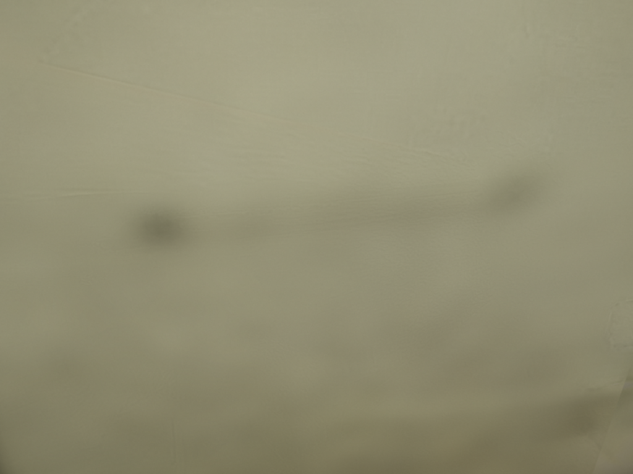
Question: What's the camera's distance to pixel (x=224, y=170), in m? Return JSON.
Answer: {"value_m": 1.44}

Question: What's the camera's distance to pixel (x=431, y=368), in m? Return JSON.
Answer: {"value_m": 1.85}

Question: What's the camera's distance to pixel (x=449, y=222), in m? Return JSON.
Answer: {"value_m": 1.58}

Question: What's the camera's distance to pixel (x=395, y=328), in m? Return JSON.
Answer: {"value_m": 1.75}

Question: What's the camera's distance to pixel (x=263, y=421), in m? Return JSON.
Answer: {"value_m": 1.89}

